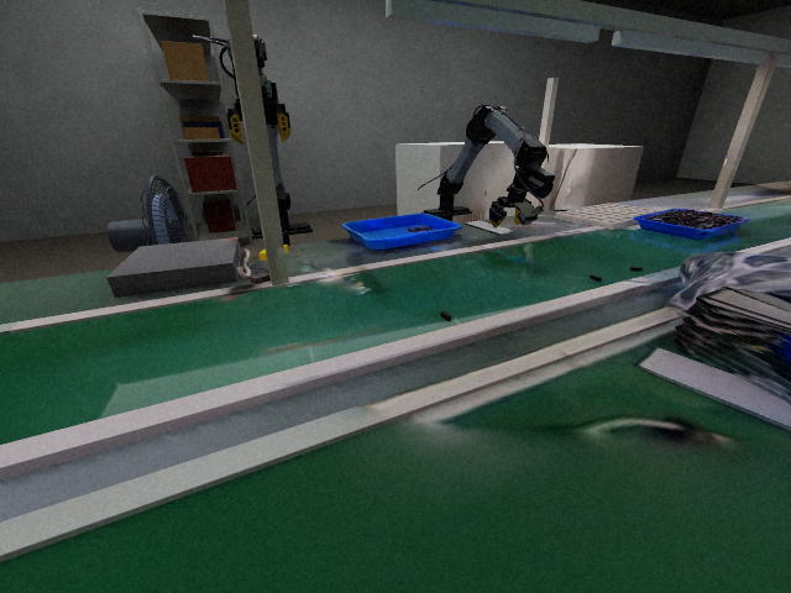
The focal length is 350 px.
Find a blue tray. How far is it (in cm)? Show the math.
Location: (386, 227)
Opposite edges: (351, 237), (459, 223)
Size in the image = sqrt((459 - 351)^2 + (237 - 223)^2) = 109 px
Actual size ≈ 38.0 cm
Distance from the camera = focal length * actual size / size in the image = 350 * 38.0 / 109 = 122.0 cm
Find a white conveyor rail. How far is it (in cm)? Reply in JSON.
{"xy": [141, 307], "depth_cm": 75.6}
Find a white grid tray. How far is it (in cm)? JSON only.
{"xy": [614, 216], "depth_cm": 139.1}
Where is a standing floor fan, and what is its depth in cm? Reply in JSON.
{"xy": [122, 241], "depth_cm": 121.1}
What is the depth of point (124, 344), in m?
0.633
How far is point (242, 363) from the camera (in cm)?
57.3
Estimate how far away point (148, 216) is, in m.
1.104
